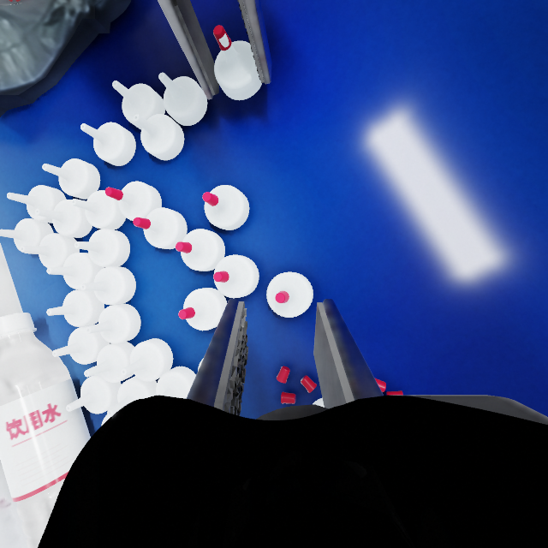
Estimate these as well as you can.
- Which is at less depth: the spot at (23, 213) or the bare white cap @ (160, 126)? Use a full sentence.
- When the spot at (23, 213) and the bare white cap @ (160, 126) are compared by distance to the camera, the closer is the bare white cap @ (160, 126).
- Which is at less depth: the spot at (31, 410) or the spot at (473, 75)? Use a full sentence.
- When the spot at (31, 410) and the spot at (473, 75) are compared by distance to the camera, the closer is the spot at (473, 75).
- Which is at less depth: the spot at (76, 169) or the spot at (449, 315)? Use a full sentence.
- When the spot at (76, 169) and the spot at (449, 315) are compared by distance to the camera, the closer is the spot at (449, 315).
